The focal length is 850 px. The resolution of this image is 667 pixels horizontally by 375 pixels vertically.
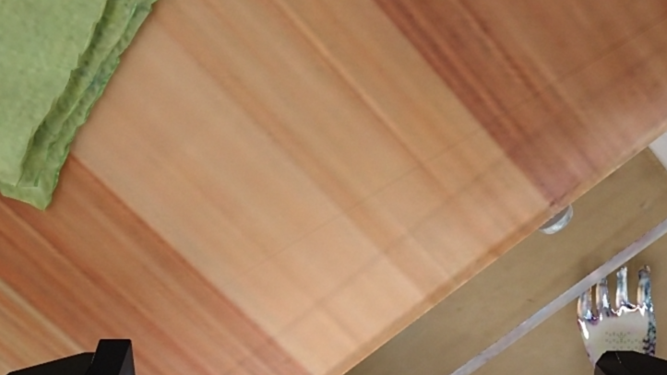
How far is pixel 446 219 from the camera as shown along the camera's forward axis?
16.2cm

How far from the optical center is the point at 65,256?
0.542 feet

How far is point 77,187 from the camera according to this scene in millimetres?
160

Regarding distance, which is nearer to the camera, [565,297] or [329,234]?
[565,297]

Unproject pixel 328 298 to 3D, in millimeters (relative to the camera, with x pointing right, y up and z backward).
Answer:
(-1, -22, -168)

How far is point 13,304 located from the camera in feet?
0.555

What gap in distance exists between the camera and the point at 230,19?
14.8cm

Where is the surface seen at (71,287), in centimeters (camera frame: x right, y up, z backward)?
(-5.2, -2.0, -16.8)

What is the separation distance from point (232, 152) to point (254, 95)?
0.039 ft

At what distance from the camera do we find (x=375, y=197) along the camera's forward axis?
16.0 centimetres

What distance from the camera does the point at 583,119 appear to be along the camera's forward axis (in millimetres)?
154

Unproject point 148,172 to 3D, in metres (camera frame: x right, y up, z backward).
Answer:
(-0.034, 0.003, -0.158)

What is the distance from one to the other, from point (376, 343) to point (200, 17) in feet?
0.239

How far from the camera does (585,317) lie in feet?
0.943

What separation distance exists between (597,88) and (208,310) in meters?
0.086

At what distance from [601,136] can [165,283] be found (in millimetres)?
88

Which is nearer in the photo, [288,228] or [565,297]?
[565,297]

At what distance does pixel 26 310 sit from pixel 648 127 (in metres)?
0.125

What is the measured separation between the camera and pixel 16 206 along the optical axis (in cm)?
16.1

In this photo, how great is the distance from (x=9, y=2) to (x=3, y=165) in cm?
2.9
